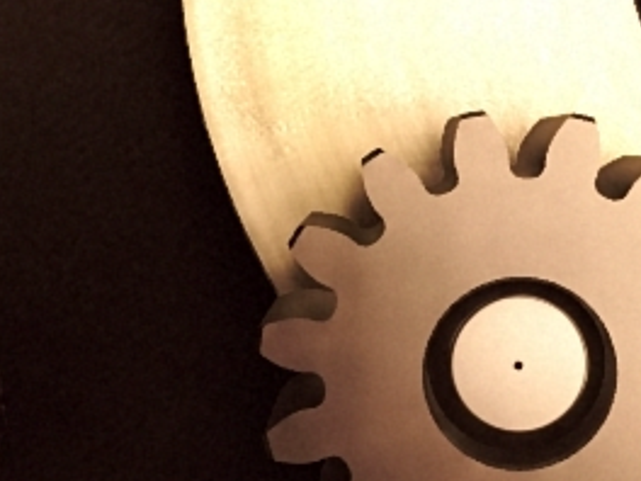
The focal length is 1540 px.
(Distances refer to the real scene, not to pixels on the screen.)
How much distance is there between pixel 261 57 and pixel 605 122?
0.111 feet

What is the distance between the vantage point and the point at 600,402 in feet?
0.41

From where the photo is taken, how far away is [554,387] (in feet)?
0.40

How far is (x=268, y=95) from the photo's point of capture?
0.485ft

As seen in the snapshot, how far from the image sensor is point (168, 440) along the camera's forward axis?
15.8 centimetres

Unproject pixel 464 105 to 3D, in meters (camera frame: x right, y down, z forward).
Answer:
(0.014, -0.013, 0.147)

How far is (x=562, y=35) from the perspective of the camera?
0.15m

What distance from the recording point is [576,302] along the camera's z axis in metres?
0.12

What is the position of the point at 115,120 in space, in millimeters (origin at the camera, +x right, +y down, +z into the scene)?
(-21, -12, 157)

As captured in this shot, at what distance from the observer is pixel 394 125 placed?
0.15 metres

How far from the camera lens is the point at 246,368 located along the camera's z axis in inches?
6.21

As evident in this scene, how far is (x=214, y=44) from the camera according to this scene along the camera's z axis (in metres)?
0.15

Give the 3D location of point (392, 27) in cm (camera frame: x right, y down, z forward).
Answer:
(0.7, -2.0, 14.7)
